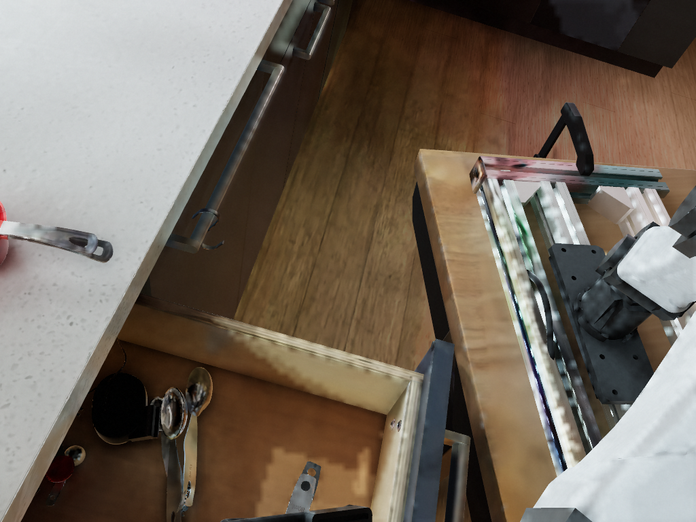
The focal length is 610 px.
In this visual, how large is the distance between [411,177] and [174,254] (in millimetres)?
1371

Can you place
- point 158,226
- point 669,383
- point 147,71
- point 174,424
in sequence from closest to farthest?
point 669,383
point 158,226
point 174,424
point 147,71

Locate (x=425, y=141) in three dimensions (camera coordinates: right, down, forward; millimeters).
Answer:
(265, -409, 2081)

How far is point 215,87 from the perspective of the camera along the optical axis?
665mm

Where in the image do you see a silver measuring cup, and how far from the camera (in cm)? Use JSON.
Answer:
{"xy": [295, 505], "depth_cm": 52.7}

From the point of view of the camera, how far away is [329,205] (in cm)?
182.2

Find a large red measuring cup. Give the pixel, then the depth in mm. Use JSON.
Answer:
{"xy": [3, 250], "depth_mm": 478}

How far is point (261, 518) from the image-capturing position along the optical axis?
31.0 centimetres

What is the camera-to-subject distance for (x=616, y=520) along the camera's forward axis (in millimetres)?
189

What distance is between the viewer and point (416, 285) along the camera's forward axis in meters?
1.712

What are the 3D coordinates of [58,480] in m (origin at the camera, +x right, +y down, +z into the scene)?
(-0.259, 0.196, 0.542)

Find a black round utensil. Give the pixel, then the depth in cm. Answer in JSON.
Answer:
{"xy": [110, 408], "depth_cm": 57.6}

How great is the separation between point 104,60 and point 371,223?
1210mm

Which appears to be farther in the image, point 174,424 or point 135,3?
point 135,3

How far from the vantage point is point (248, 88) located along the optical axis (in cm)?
81.2

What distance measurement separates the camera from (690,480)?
19.4 cm

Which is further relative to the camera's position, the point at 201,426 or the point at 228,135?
the point at 228,135

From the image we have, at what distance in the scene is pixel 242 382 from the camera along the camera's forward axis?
0.638m

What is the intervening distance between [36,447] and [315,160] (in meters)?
1.574

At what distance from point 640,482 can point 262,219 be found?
4.103ft
